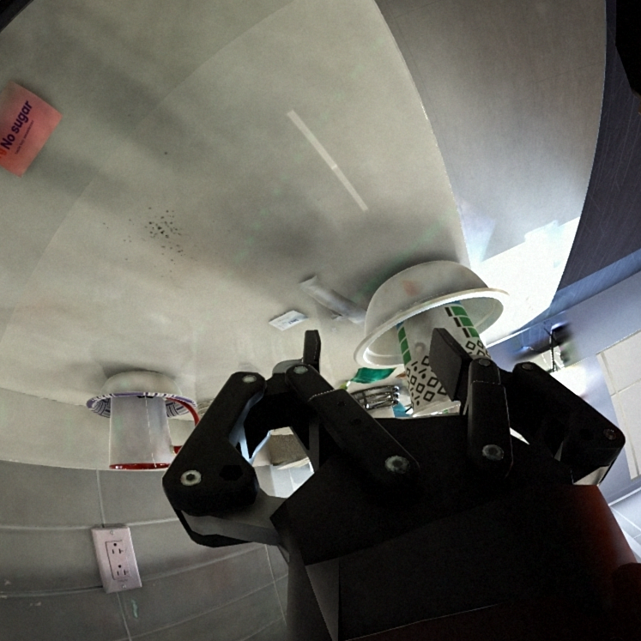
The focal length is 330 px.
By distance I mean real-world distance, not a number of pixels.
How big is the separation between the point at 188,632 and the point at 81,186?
70.6cm

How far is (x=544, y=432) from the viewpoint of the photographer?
100 millimetres

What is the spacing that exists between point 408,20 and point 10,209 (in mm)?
1075

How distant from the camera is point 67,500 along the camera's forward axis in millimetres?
350

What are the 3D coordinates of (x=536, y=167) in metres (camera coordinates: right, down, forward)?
(1.101, -0.774, 1.296)

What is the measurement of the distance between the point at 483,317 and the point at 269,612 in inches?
30.90

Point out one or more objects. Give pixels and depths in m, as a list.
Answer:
- patterned bowl [123,385]: 0.330 m
- white bowl [428,279]: 0.249 m
- pink packet [15,132]: 0.086 m

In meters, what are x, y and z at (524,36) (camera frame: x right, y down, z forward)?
(0.713, -0.984, 0.677)

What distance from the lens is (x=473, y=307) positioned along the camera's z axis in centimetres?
32.1

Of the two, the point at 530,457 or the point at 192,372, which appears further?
the point at 192,372

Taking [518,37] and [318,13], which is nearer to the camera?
[318,13]

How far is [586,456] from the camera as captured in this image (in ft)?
0.233

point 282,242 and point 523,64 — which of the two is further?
point 523,64

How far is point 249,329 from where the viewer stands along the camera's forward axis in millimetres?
325

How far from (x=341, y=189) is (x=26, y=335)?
1.047ft

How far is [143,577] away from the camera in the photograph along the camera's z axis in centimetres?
38.5

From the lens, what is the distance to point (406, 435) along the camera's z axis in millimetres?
89

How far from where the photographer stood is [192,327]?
0.968ft
